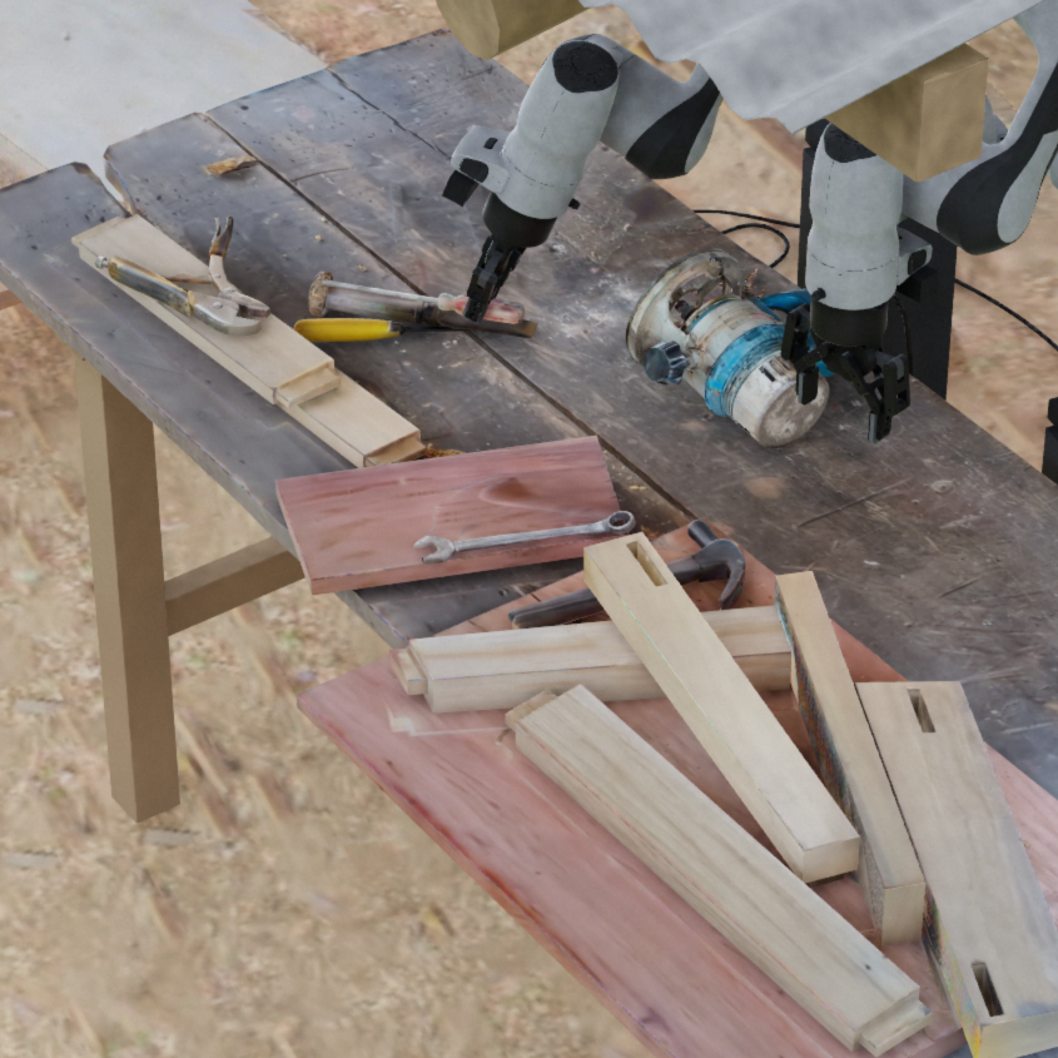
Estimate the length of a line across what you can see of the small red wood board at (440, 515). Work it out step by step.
Real size: about 34.6 cm
Edge pixels: (291, 537), (614, 491)
Size in the image = sqrt((614 - 291)^2 + (537 - 491)^2) = 326 px
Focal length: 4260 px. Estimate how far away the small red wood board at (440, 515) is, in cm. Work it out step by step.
Depth = focal length * real size / size in the image = 4260 * 34.6 / 326 = 452.1 cm
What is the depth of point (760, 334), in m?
4.585
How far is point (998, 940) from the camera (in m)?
3.900
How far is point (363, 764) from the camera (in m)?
4.201
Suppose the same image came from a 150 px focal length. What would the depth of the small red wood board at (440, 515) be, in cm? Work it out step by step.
Depth = focal length * real size / size in the image = 150 * 34.6 / 326 = 15.9 cm
